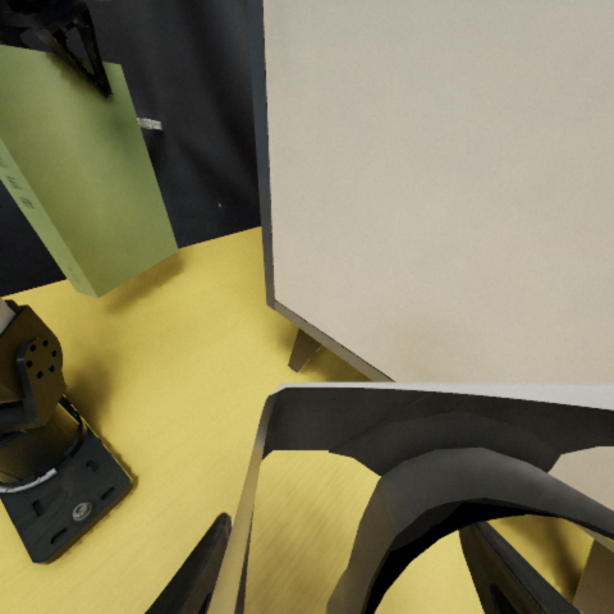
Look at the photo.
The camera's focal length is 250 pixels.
Query: Do we move right or left to line up with the surface at (x=598, y=128)?
Result: Right
Query: How much further along its pointing direction must the tool tip go to reach the level of the surface at (x=598, y=128)?
Result: 3.3 centimetres
Query: TCP to the surface at (x=27, y=523), side/vertical/depth components?
Result: 25.4 centimetres to the left, 12.6 centimetres down, 7.8 centimetres forward
Query: Relative to the claw's center line in the wrist camera, how far up or down is the surface at (x=598, y=128)?
Result: 14.1 centimetres up
